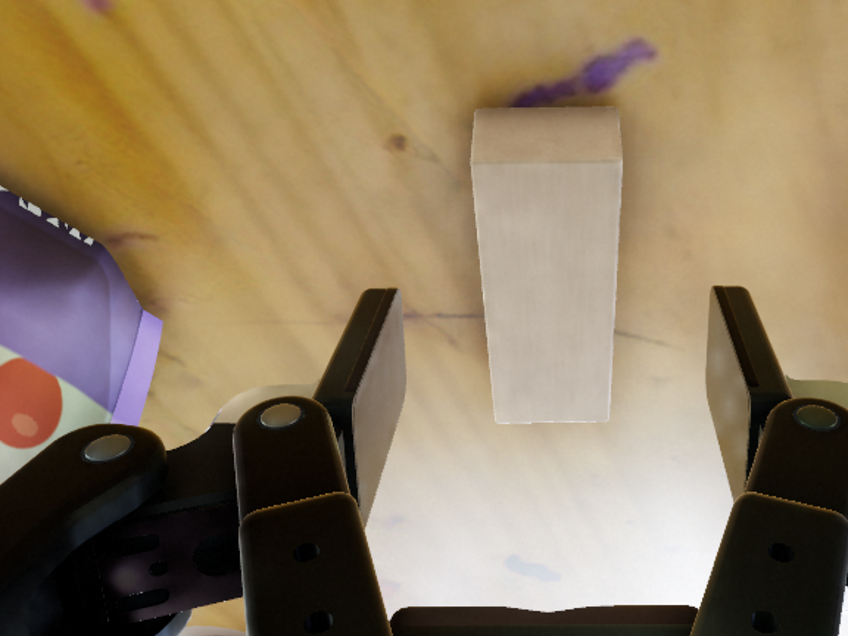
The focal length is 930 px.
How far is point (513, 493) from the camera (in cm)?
25.1
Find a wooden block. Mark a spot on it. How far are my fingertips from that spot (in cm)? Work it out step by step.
Where the fingertips would meet: pixel (553, 328), depth ≈ 16.4 cm
Wooden block: pixel (541, 158), depth ≈ 15.2 cm
Ahead = object depth - fingertip depth = 15.2 - 16.4 = -1.2 cm
Right of the fingertips ≈ -0.2 cm
Down from the fingertips ≈ -2.9 cm
Distance = √(ahead² + right² + down²) = √((-1.2)² + (-0.2)² + (-2.9)²) = 3.1 cm
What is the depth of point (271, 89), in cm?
15.8
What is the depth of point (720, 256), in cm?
18.9
